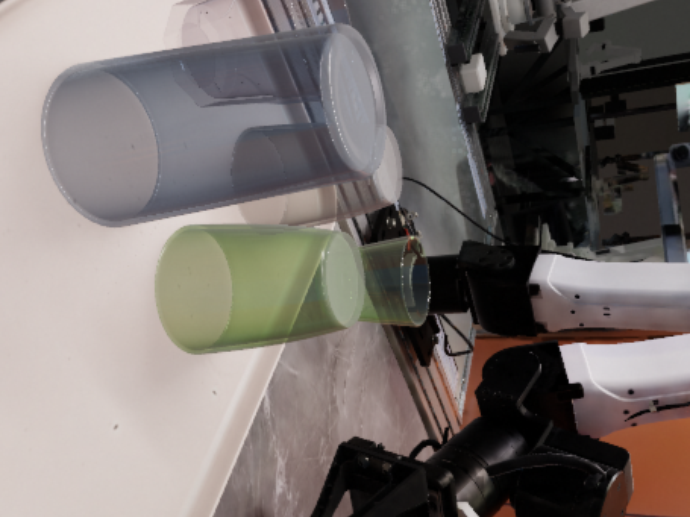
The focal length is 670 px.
**Question:** When you look at this picture and think about how far things are from the camera, which would you say is nearer, the spot at pixel (428,407) or the greyish-blue glass @ (153,114)?
**Answer:** The greyish-blue glass @ (153,114)

**Question:** Which one is closer to the lens, the spot at pixel (319,507) or the spot at pixel (111,246), in this image?
**Answer:** The spot at pixel (111,246)

**Question:** Say which is more distant from the camera: the spot at pixel (680,367) or the spot at pixel (44,31).
**Answer:** The spot at pixel (680,367)

**Question:** So how far away from us is the green glass @ (266,308) in this picture? [millimetres]
**Answer:** Approximately 346 mm

